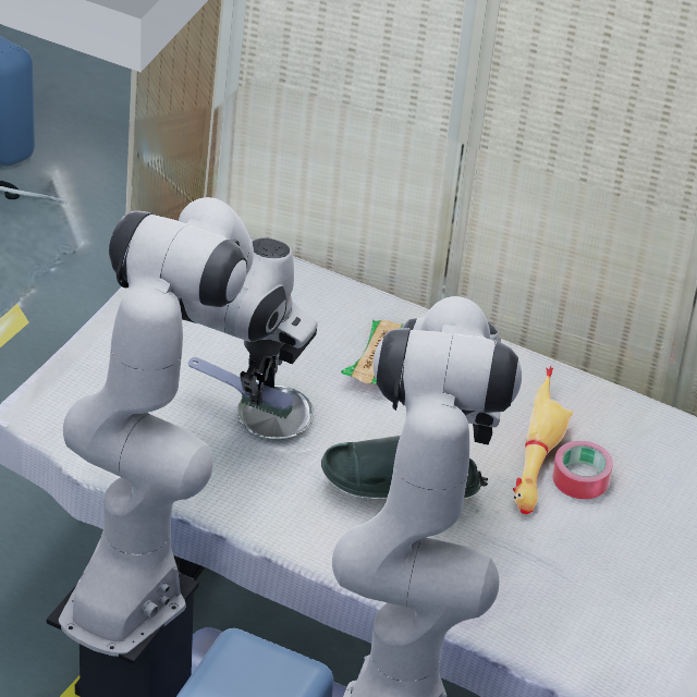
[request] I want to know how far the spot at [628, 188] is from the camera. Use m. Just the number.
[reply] 4.61
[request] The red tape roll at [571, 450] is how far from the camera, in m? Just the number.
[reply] 4.48
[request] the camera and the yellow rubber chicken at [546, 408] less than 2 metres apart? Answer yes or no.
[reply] No
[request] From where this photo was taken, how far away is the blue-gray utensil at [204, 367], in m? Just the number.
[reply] 4.52
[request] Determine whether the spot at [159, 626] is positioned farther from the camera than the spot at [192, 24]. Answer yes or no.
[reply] No
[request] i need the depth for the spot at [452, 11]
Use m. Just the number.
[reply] 4.49
